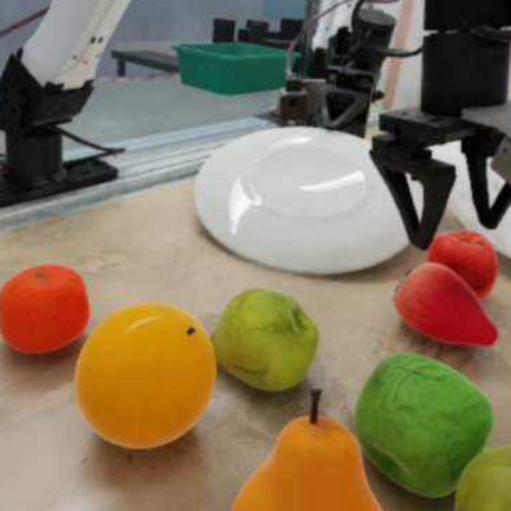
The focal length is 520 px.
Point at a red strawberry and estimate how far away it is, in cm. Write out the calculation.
Position in the image: (442, 296)
Endpoints: (425, 334), (470, 289)
Apparent size = √((470 − 425)² + (334 − 289)²) = 64 px
Real size ≈ 5.0 cm
Depth = focal length × real size / apparent size = 520 × 5.0 / 64 = 40.6 cm
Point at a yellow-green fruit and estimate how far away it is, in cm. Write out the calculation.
Position in the image: (256, 338)
Endpoints: (221, 315), (312, 360)
Apparent size = √((312 − 221)² + (360 − 315)²) = 102 px
Real size ≈ 6.6 cm
Depth = focal length × real size / apparent size = 520 × 6.6 / 102 = 33.6 cm
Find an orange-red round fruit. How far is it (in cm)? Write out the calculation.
Position in the image: (36, 310)
Endpoints: (32, 268), (52, 349)
Apparent size = √((52 − 32)² + (349 − 268)²) = 83 px
Real size ≈ 5.6 cm
Depth = focal length × real size / apparent size = 520 × 5.6 / 83 = 35.1 cm
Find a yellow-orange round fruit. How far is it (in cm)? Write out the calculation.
Position in the image: (154, 383)
Endpoints: (75, 375), (214, 375)
Apparent size = 214 − 75 = 139 px
Real size ≈ 7.3 cm
Depth = focal length × real size / apparent size = 520 × 7.3 / 139 = 27.3 cm
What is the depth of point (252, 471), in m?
0.282
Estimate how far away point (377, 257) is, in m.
0.490
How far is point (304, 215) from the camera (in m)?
0.522
